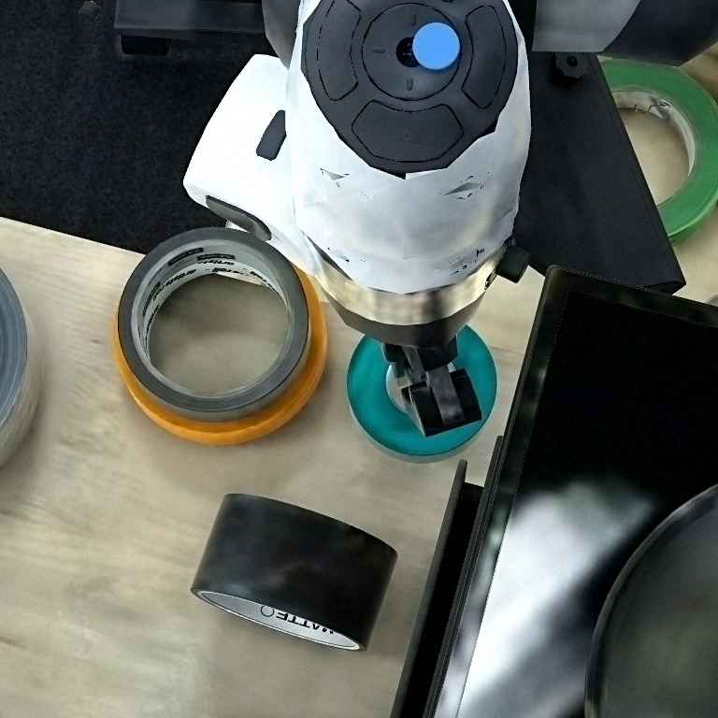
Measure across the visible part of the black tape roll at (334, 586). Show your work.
Actual size ≈ 8.7 cm
Edge pixels: (206, 541), (383, 600)
Apparent size = √((383 − 206)² + (600 − 541)²) = 187 px
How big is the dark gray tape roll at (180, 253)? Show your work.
Actual size ≈ 9.7 cm
Edge pixels: (214, 227), (214, 422)
Apparent size = 422 − 227 = 195 px
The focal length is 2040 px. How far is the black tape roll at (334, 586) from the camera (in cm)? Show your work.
Distance = focal length × actual size ÷ apparent size = 2040 × 8.7 ÷ 187 = 94.9 cm
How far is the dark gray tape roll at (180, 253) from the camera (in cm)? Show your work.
Distance = focal length × actual size ÷ apparent size = 2040 × 9.7 ÷ 195 = 101.5 cm
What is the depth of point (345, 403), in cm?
103.8
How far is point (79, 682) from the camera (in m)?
1.004
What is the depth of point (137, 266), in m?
1.009
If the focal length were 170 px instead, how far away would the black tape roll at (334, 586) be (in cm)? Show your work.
Distance = focal length × actual size ÷ apparent size = 170 × 8.7 ÷ 187 = 7.9 cm
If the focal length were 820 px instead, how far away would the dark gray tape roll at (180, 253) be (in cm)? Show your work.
Distance = focal length × actual size ÷ apparent size = 820 × 9.7 ÷ 195 = 40.8 cm
